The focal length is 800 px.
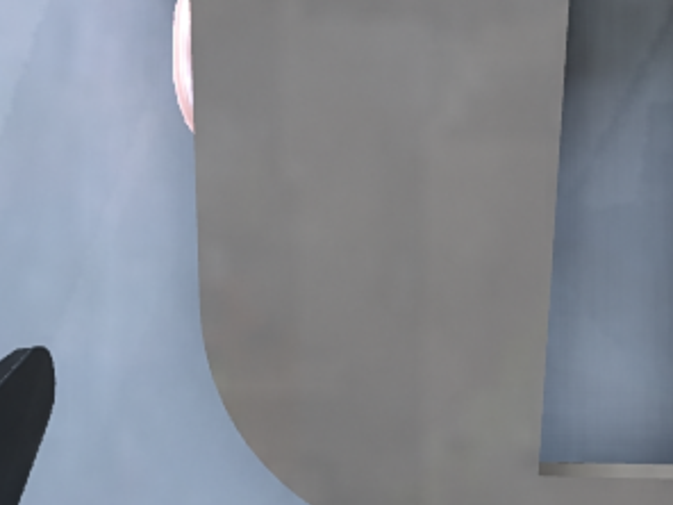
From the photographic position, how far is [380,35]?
9.7 centimetres

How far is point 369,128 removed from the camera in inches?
3.91

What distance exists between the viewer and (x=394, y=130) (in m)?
0.099

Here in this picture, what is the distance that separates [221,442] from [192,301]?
0.027m

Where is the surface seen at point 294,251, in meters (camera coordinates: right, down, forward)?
(-0.005, 0.000, 0.103)

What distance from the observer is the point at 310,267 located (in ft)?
0.340

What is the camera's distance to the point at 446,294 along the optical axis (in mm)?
104

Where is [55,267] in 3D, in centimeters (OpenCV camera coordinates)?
(-5.3, 0.2, 15.4)

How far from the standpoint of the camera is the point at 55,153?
149mm

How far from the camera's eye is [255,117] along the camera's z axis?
0.326 ft

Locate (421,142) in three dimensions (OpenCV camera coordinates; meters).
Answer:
(0.011, -0.014, 0.100)

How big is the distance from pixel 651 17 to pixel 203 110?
6.7 cm

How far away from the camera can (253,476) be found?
15.0cm

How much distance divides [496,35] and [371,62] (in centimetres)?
1.6

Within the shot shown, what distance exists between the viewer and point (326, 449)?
0.109m
